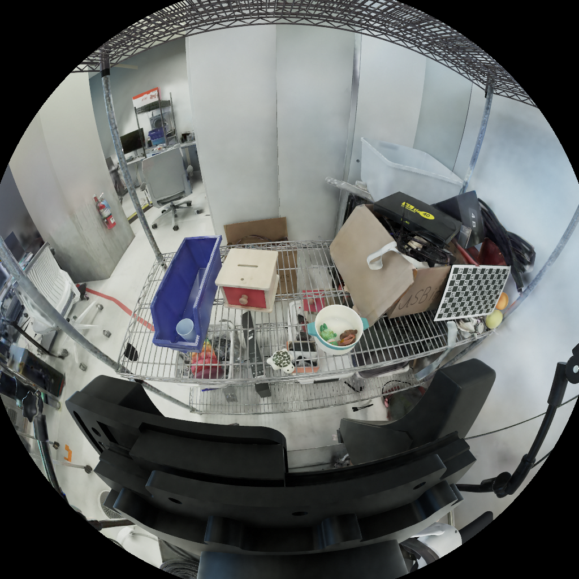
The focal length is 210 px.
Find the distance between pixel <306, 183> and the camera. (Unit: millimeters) The depth is 1242 mm.
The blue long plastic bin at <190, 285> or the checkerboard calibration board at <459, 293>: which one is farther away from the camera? That would be the blue long plastic bin.
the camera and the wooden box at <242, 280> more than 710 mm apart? No.
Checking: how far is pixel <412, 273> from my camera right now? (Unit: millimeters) About 449 mm from the camera.
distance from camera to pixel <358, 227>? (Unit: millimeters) 656 mm, roughly.
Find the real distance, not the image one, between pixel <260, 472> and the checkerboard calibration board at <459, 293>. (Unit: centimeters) 70.0 cm or so.
